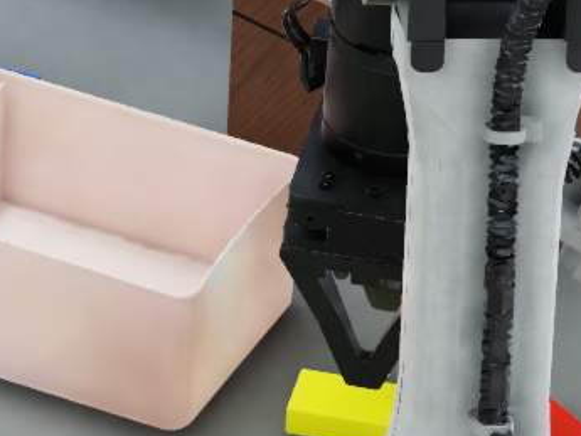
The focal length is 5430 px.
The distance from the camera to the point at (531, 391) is 1.8 m.
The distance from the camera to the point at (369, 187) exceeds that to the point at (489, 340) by 0.3 m.
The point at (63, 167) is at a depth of 2.3 m.
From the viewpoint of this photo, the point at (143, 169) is 2.2 m away.
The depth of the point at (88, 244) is 2.3 m.
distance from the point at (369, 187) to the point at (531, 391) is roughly 0.3 m
